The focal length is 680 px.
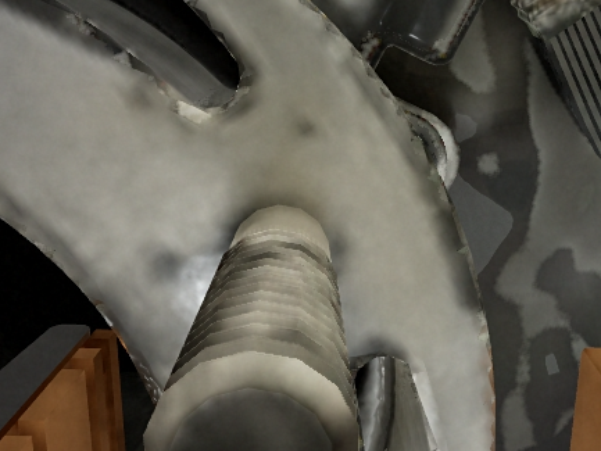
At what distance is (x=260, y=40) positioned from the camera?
4.8 cm

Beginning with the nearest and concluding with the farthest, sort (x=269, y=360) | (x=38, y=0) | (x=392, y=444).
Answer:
(x=269, y=360)
(x=38, y=0)
(x=392, y=444)

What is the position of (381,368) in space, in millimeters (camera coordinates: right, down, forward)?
(10, 18, 84)

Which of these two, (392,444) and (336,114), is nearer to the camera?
(336,114)

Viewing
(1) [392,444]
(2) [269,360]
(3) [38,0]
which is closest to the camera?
(2) [269,360]

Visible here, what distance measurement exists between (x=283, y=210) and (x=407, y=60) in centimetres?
9.4

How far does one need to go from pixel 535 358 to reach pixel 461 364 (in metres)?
0.108

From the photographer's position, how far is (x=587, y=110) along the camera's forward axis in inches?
5.20

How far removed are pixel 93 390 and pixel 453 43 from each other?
5.4 cm

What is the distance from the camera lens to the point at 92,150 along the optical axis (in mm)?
50

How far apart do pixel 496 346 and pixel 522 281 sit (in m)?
0.017

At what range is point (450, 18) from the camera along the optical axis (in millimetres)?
77

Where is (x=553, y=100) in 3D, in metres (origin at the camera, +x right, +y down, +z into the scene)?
(0.051, -0.025, 0.134)

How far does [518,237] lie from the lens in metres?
0.142

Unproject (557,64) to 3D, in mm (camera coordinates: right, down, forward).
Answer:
(50, -31, 128)

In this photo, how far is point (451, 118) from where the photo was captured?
0.137 meters

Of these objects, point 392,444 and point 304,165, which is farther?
point 392,444

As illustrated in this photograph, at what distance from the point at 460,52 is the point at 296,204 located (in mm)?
95

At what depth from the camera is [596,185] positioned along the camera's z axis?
0.139m

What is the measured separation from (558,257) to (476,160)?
2.9 cm

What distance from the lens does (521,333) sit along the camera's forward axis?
15.0cm

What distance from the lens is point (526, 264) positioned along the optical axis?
0.475 ft
